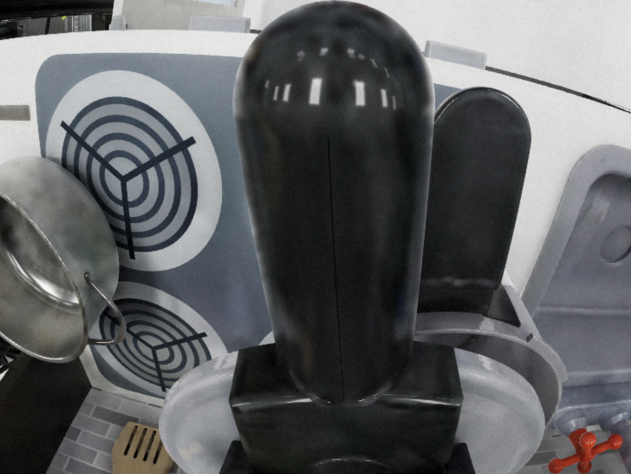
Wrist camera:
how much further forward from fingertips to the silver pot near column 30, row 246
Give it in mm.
116 millimetres
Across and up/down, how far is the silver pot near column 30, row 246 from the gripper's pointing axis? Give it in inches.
8.8 inches left, then 1.1 inches up
